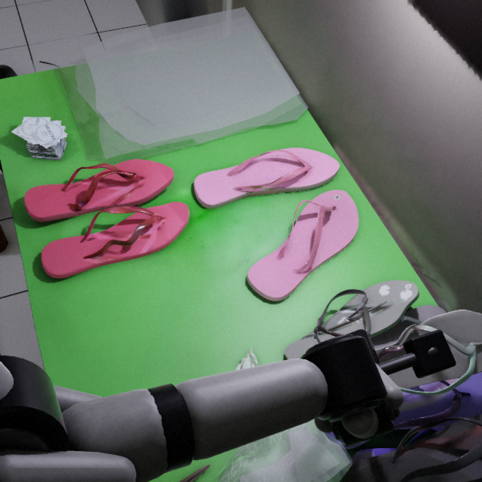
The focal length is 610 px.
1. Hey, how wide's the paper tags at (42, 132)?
Approximately 0.048 m
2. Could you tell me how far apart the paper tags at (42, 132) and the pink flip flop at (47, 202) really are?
Approximately 0.156 m
